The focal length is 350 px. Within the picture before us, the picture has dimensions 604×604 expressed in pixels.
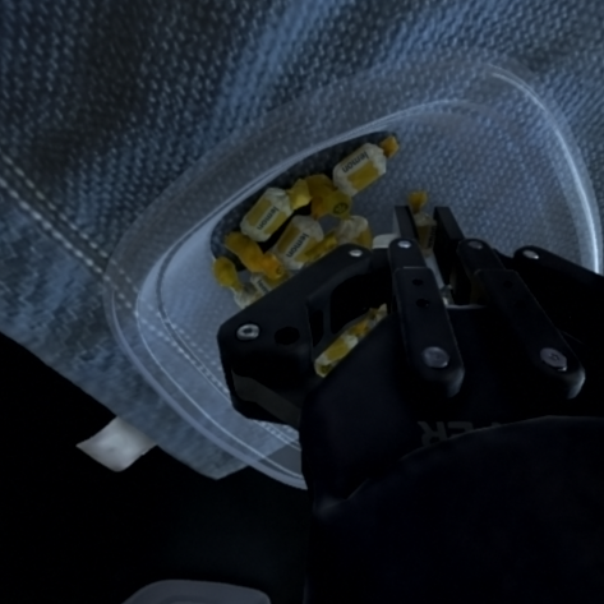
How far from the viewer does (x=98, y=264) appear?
186 millimetres

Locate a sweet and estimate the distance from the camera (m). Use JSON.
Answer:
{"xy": [273, 204], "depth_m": 0.149}

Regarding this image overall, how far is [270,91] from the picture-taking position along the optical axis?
13.0 cm

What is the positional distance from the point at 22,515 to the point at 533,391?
357 mm

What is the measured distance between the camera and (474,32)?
4.44 inches

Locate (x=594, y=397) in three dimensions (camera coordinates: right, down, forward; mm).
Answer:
(63, 20, 71)

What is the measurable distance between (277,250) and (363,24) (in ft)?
0.330

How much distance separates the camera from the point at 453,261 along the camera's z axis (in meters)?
0.127

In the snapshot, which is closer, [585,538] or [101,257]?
[585,538]

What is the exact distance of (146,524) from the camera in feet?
1.112

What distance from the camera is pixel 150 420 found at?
0.250 meters

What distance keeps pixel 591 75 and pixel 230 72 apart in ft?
0.508

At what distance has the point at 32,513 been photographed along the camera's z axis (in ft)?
1.050

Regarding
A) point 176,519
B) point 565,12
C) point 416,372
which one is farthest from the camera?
point 176,519

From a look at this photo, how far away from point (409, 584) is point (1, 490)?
1.105 ft

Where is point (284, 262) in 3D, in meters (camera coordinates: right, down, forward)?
(-0.005, -0.022, 0.166)

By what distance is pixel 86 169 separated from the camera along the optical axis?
0.151 metres

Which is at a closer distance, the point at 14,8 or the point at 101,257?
the point at 14,8
